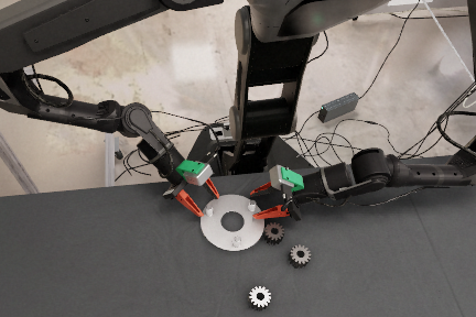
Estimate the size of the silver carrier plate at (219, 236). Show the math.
Physical span: about 13.7 cm
Edge pixels: (200, 223), (264, 223)
Span in pixels = 264 - 200 = 64 px
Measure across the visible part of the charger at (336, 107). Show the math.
Physical span: about 22.8 cm
Edge pixels: (318, 115), (358, 99)
Span in pixels = sqrt((358 - 318)^2 + (115 - 99)^2) = 43 px
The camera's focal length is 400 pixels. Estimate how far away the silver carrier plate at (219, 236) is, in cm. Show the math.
Distance from the camera = focal length * physical span / span in pixels = 400 * 13.7 / 64 = 85.6 cm
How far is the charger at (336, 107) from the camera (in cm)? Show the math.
Distance from the camera = focal length * physical span / span in pixels = 400 * 22.8 / 43 = 212.1 cm
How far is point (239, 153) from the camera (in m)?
1.40
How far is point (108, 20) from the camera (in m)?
0.59
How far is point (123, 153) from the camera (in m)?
2.13
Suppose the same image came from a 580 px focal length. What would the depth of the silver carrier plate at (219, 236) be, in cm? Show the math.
Distance from the camera = focal length * physical span / span in pixels = 580 * 13.7 / 64 = 124.2 cm
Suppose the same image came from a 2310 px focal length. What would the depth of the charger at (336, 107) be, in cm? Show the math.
Distance from the camera = focal length * physical span / span in pixels = 2310 * 22.8 / 43 = 1224.8 cm
